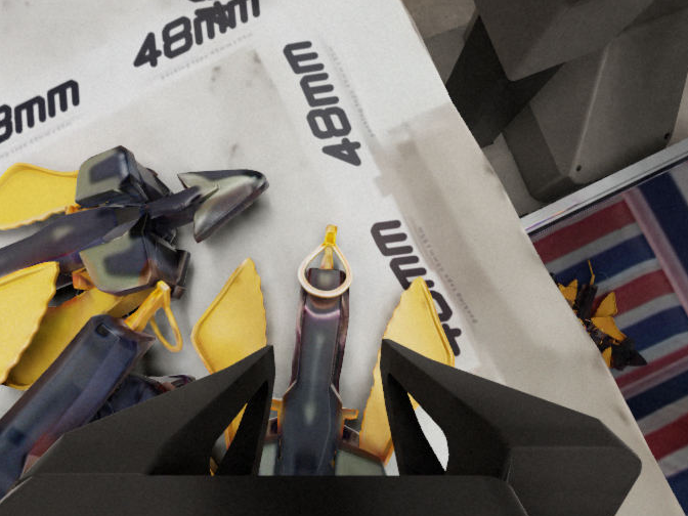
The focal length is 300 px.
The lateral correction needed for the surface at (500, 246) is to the right.
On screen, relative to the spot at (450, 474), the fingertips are higher.
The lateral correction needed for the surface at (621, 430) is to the right.
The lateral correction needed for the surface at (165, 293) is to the left.
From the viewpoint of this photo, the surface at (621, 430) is 8 inches away.
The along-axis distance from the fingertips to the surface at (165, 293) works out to 2 inches.
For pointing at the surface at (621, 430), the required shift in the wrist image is down.
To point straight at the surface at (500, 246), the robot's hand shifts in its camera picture up.
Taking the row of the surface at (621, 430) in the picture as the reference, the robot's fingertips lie above it.
